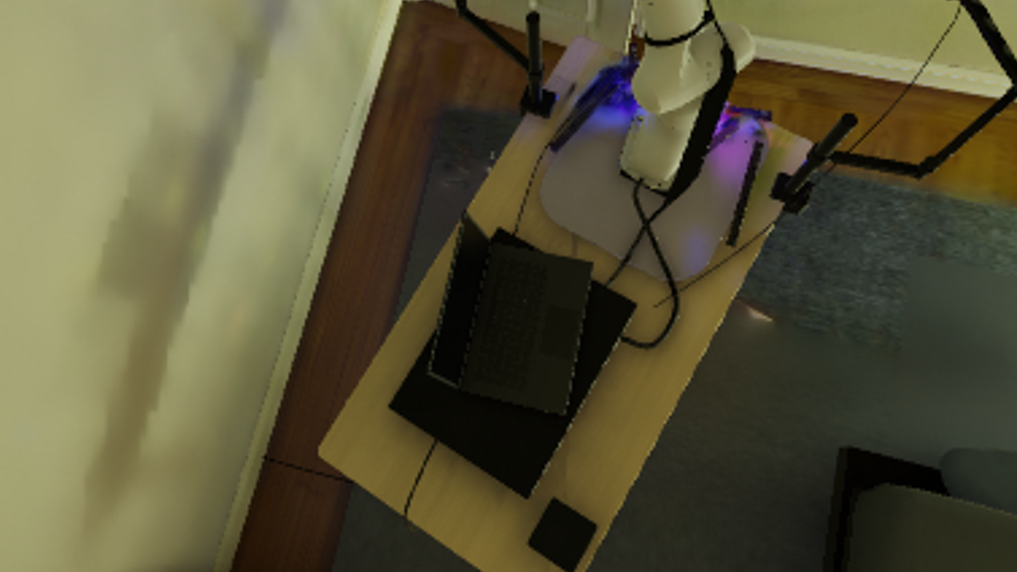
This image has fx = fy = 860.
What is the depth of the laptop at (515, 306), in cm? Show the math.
Actual span ≈ 33.5 cm
Edges: (494, 399), (528, 251)
Apparent span = √((528 - 494)² + (399 - 251)²) = 152 px
Depth = focal length · actual span / apparent span = 860 · 33.5 / 152 = 189.5 cm
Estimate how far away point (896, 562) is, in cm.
203.1
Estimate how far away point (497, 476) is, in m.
1.820
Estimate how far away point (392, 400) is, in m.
1.908
